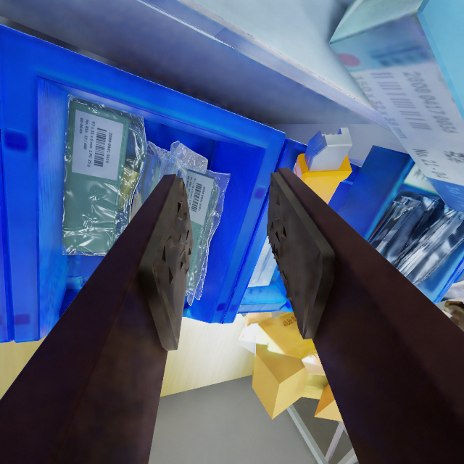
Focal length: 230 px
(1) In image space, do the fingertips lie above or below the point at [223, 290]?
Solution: above
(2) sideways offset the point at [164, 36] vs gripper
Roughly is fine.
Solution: 6 cm to the left
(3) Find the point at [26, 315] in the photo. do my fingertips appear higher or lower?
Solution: higher
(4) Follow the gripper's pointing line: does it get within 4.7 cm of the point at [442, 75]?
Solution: no
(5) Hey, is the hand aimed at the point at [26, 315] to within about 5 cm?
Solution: no
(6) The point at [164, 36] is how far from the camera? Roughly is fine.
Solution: 26 cm
